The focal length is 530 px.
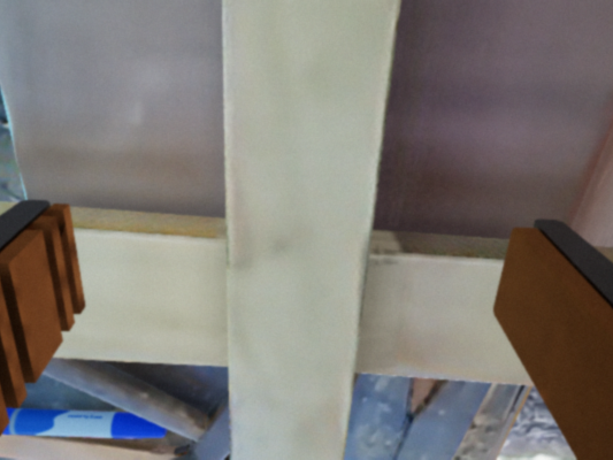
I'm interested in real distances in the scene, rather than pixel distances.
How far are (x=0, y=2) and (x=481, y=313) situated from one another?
161 mm

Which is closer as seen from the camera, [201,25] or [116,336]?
[201,25]

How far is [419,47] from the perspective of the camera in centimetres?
14.4

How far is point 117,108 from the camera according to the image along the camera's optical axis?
0.152 m

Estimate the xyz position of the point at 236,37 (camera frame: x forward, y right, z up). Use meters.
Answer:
(0.110, -0.015, 0.040)

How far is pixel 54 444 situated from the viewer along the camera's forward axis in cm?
41.3

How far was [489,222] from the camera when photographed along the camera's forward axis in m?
0.166

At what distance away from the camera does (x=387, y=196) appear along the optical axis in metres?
0.163

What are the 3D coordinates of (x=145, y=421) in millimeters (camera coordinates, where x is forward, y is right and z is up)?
(399, -122, -145)

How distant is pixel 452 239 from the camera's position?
0.529 feet

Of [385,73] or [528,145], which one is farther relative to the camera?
[528,145]

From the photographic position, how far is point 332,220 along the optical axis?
128 mm

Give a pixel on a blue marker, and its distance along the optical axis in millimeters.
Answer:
(100, 423), 395 millimeters

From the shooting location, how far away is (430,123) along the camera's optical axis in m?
0.153

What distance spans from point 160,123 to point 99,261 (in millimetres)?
44

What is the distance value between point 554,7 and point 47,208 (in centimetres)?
13.4

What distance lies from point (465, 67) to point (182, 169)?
87 mm

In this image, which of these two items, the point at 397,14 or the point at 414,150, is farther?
the point at 414,150
